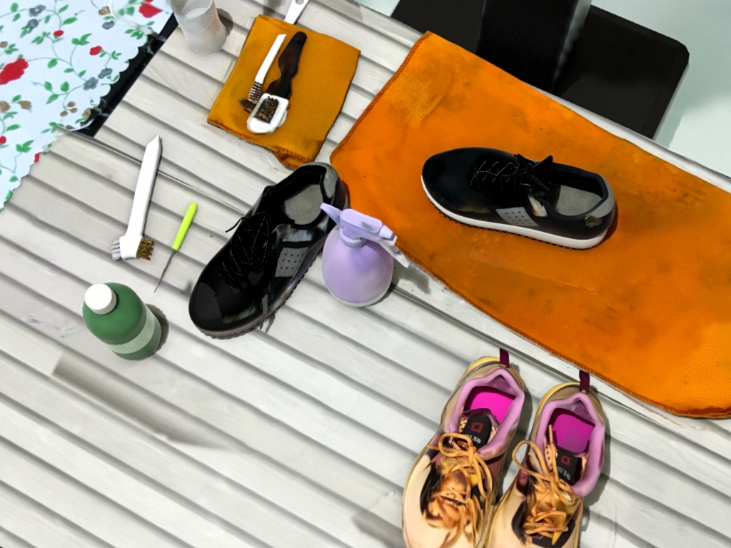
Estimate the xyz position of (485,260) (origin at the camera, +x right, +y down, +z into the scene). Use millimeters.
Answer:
(145, -17, 1183)

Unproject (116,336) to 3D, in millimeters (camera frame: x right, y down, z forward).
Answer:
(-269, 67, 1049)

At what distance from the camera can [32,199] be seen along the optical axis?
1.220 m

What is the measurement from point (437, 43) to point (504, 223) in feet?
0.906

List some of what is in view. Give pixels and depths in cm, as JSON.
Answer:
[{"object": "black sneaker", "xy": [256, 279], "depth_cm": 111.2}, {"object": "beige pink sneaker", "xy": [448, 517], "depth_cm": 103.7}, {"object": "white double-headed shoe brush", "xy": [131, 250], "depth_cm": 118.1}, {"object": "purple spray bottle", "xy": [365, 275], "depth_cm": 108.1}]

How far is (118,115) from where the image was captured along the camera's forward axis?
4.120ft

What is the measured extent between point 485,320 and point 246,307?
28.4 centimetres

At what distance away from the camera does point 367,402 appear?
1133 mm

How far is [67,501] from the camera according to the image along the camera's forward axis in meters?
1.104

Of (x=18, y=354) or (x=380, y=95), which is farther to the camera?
(x=380, y=95)

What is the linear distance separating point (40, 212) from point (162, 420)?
0.312 meters

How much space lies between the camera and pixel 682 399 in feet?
3.676

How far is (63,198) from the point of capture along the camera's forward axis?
4.003 feet

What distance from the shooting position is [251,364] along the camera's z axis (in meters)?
1.150

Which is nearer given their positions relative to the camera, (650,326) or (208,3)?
(650,326)

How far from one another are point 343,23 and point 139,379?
0.535m

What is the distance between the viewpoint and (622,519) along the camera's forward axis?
1088 mm

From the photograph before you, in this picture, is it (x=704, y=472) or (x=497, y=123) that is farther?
(x=497, y=123)
